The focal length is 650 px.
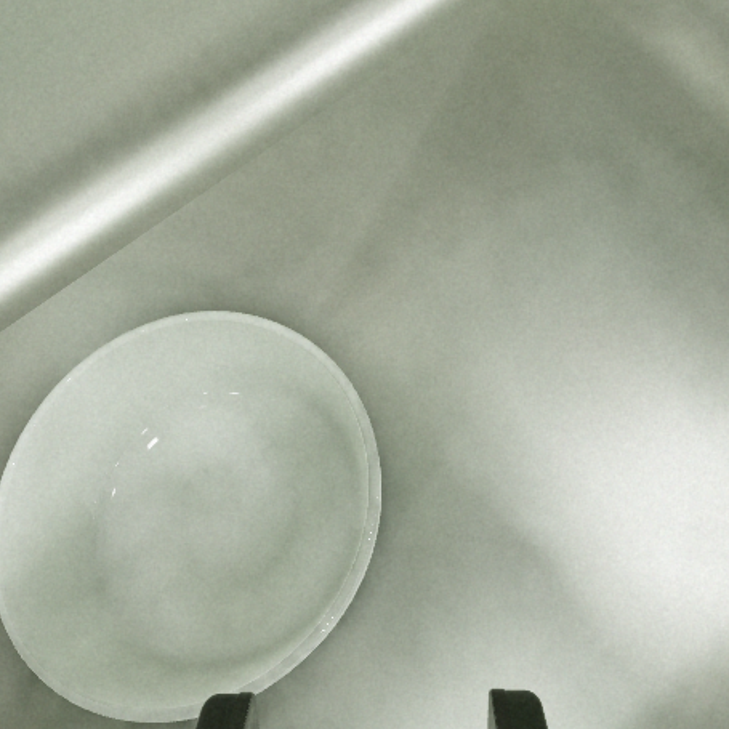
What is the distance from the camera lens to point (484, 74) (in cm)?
25.8

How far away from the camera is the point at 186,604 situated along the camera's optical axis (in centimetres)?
22.1

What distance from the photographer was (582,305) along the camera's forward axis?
236 millimetres

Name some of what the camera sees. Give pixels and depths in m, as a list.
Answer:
- white bowl (220, 425): 0.242 m

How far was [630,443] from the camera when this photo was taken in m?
0.224

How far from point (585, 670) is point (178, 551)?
14.3 centimetres

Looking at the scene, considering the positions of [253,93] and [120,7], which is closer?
[120,7]

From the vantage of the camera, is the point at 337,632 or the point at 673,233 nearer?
the point at 337,632

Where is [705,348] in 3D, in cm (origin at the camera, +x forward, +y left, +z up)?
(23.0, -12.3, 0.6)

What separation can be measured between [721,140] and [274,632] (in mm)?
242

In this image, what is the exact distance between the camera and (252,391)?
9.38 inches

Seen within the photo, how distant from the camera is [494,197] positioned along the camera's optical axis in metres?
0.247

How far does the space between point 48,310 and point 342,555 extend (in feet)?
0.436

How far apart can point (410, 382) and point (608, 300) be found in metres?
0.079

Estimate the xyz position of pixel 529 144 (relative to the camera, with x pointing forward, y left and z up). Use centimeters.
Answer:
(25.1, -6.4, 8.4)

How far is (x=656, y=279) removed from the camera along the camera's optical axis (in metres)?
0.237

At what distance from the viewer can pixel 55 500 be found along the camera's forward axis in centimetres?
21.8
